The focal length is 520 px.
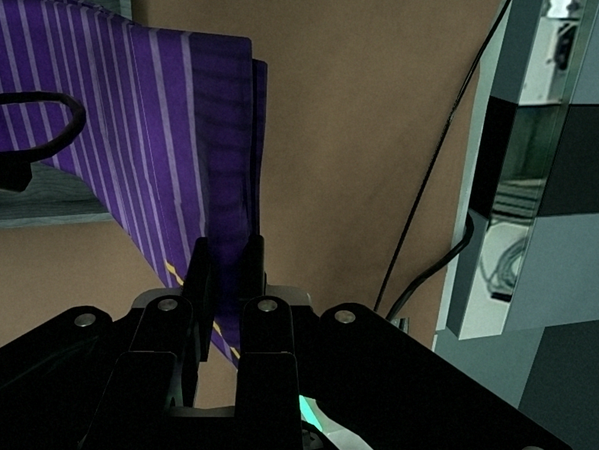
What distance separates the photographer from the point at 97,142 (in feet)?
1.075

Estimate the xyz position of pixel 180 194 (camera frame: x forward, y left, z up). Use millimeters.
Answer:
(215, 50, 13)

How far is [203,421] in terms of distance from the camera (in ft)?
0.315

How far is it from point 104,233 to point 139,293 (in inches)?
3.07

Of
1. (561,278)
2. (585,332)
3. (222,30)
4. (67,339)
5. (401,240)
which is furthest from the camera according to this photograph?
(585,332)

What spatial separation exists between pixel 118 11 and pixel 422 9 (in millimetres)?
283

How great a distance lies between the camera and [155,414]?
0.089 meters

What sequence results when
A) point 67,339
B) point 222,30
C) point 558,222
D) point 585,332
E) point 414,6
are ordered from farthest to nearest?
point 585,332, point 558,222, point 414,6, point 222,30, point 67,339

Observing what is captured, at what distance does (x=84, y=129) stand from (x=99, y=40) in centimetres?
9.5

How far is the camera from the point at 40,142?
1.321 ft

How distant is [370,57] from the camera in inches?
20.13

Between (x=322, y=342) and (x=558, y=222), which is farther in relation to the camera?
(x=558, y=222)

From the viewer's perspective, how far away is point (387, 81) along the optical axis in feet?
1.731

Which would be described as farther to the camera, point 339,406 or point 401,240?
point 401,240

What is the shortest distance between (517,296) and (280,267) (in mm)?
581

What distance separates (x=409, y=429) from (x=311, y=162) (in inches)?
17.39

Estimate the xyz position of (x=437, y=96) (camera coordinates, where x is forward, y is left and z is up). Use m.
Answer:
(0.551, -0.144, 0.134)

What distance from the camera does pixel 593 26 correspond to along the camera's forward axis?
779 mm

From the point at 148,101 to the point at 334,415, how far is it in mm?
148

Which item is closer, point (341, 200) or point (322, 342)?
point (322, 342)

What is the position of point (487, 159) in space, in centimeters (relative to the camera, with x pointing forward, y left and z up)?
(86.5, -30.6, 10.6)

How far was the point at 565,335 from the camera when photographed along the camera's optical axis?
1.765 meters

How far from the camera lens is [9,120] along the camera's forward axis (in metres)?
0.411
